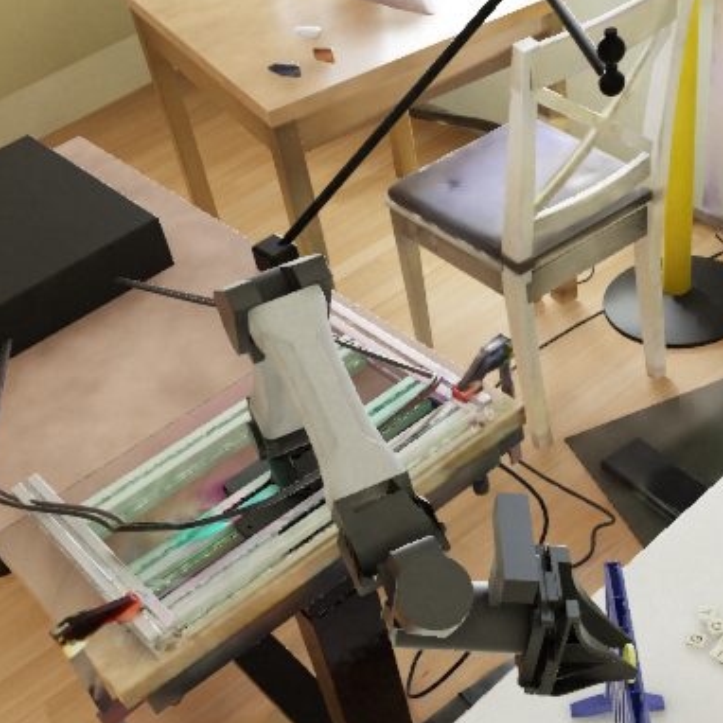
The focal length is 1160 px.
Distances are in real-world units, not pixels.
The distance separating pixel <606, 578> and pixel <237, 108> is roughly 5.2 feet.
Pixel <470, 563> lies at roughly 7.3 feet from the camera.
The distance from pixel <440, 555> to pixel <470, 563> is 4.6 feet.
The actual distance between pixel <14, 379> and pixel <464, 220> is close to 3.1 feet.
